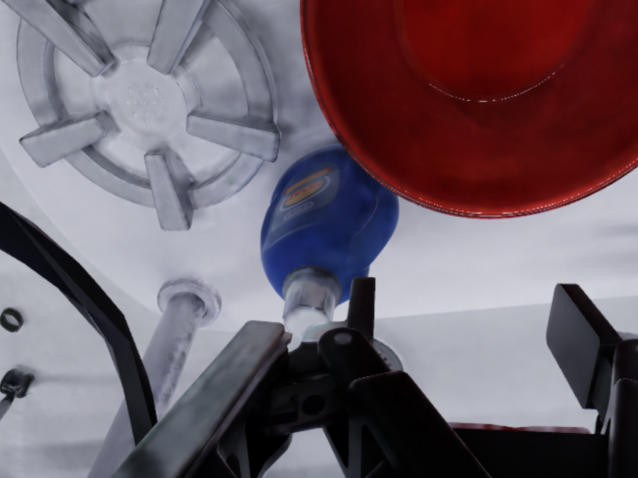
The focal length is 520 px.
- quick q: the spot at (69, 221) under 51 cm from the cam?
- yes
